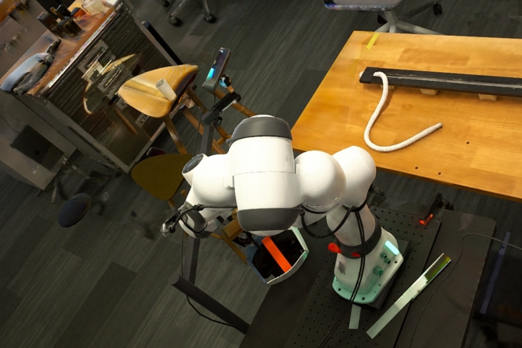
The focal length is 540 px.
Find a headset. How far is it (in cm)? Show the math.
Location: (263, 267)
Endpoints: (251, 267), (303, 240)
Apparent size = √((303 - 251)² + (267 - 240)²) = 59 px
Real size ≈ 17.5 cm
Distance = focal length × real size / apparent size = 540 × 17.5 / 59 = 160.2 cm
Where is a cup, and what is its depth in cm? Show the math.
Location: (164, 88)
Endpoints: (158, 80), (176, 98)
Apparent size = √((176 - 158)² + (98 - 80)²) = 25 px
Real size ≈ 11.2 cm
Distance = focal length × real size / apparent size = 540 × 11.2 / 25 = 241.9 cm
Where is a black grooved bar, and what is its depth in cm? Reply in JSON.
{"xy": [430, 84], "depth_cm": 180.6}
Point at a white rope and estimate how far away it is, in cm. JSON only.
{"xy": [427, 131], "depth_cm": 175.2}
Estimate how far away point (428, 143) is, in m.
1.74
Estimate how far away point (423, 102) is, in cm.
185.3
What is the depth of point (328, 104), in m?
2.05
